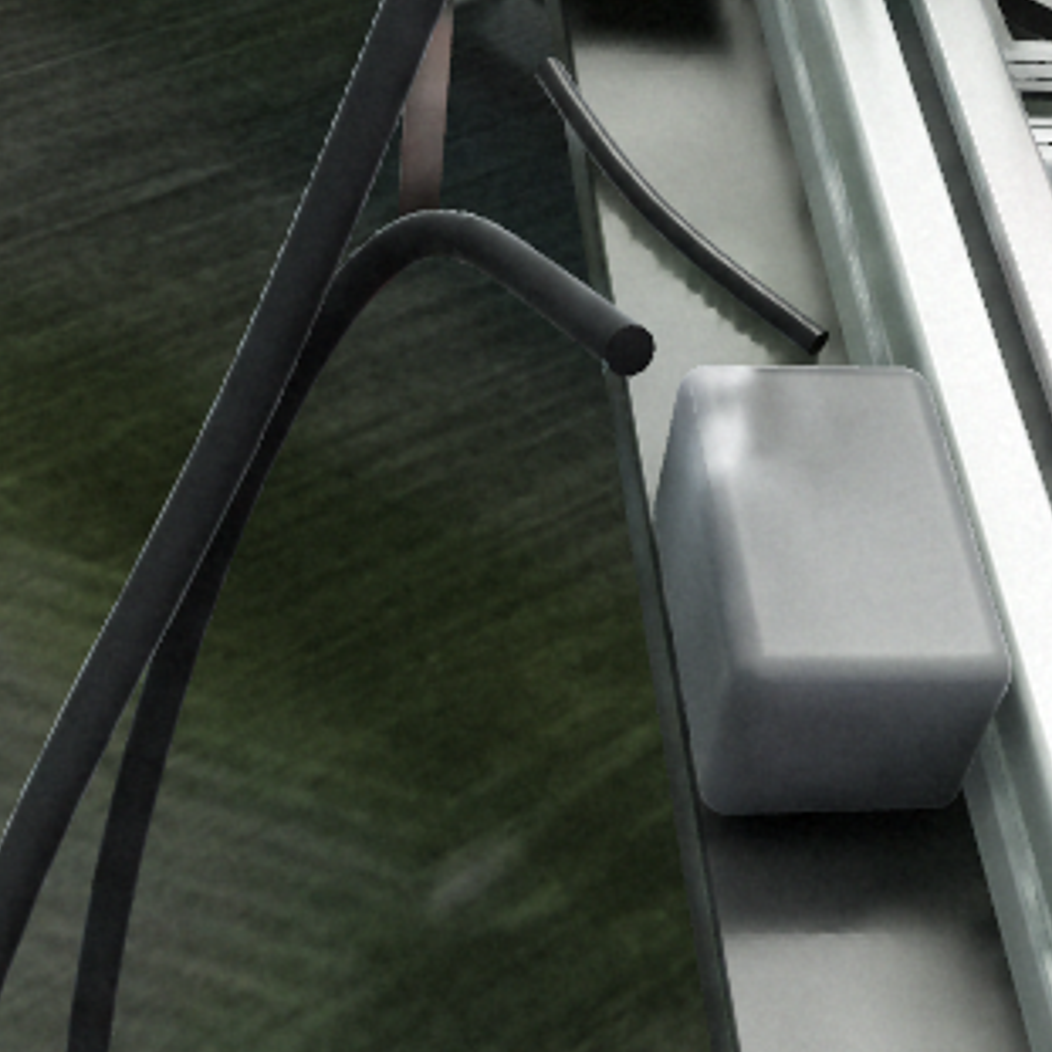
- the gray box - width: 5.5 cm
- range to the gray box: 31.7 cm
